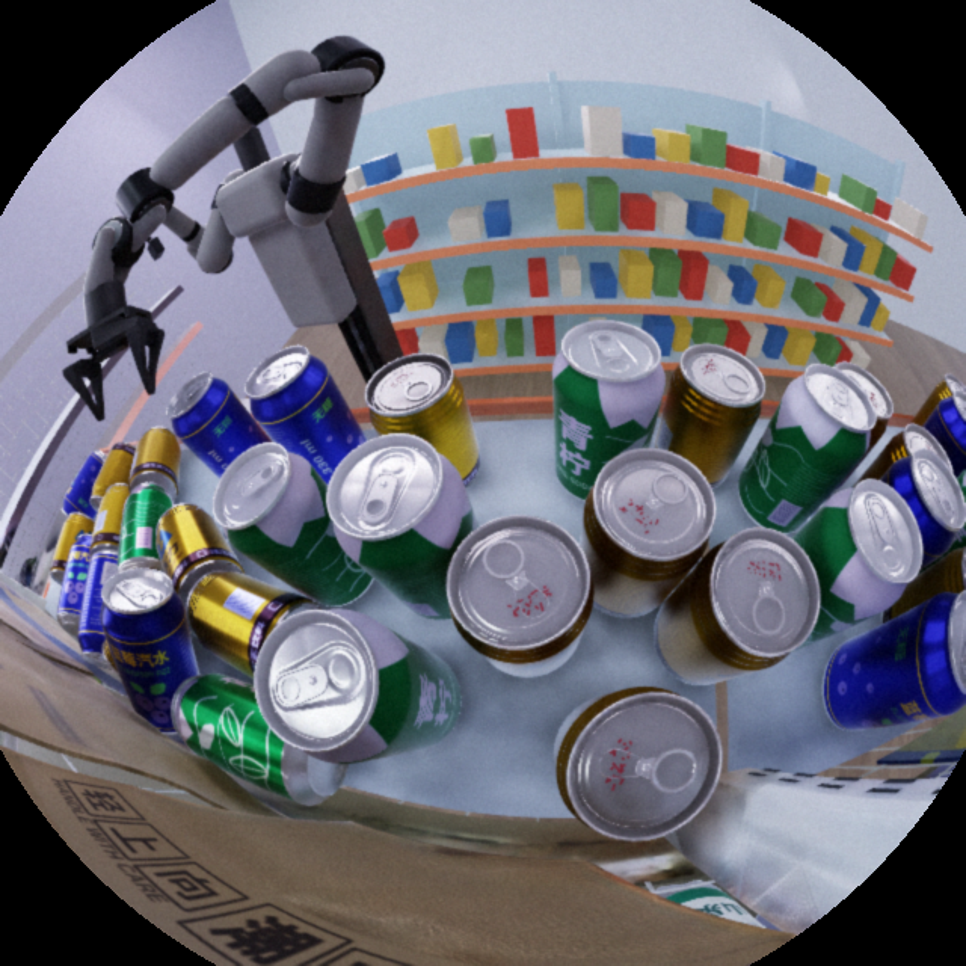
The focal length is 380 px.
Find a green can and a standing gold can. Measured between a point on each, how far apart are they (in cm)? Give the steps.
Green can: at (418, 518), depth ≈ 14.4 cm
Standing gold can: at (500, 606), depth ≈ 14.7 cm
Gap in the image plane ≈ 4.8 cm
Depth gap = 14.7 - 14.4 = 0.3 cm
Total distance = sqrt(gap in the image plane^2 + depth gap^2) = sqrt(4.8^2 + 0.3^2) = 4.8 cm
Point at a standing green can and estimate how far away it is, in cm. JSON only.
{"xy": [820, 414], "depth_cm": 14.5}
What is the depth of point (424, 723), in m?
0.14
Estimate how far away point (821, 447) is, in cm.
14.8
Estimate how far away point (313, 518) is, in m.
0.18
